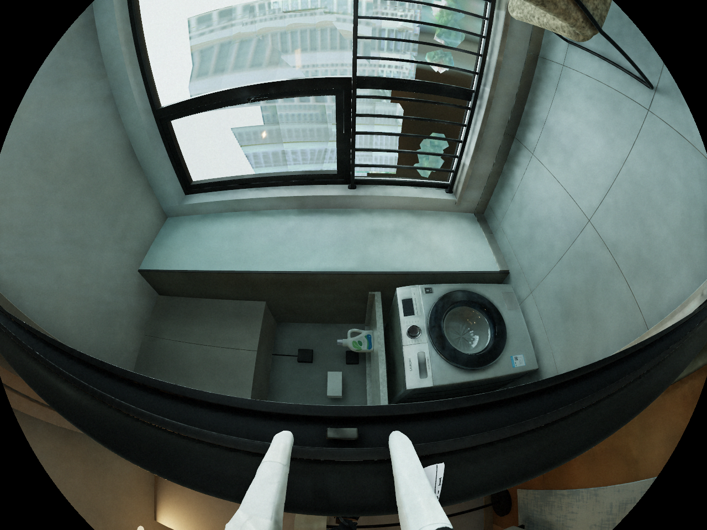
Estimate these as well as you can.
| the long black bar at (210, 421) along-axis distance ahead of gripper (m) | 0.032 |
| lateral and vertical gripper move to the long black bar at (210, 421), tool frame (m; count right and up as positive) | (-0.099, -0.037) |
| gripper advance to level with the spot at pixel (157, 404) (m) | 0.032 |
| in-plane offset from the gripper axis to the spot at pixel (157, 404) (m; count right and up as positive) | (-0.154, -0.035) |
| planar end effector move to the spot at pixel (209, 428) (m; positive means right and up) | (-0.100, -0.040) |
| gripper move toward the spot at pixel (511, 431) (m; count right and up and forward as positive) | (0.118, -0.036, 0.018) |
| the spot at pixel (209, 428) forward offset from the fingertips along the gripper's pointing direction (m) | 0.027 |
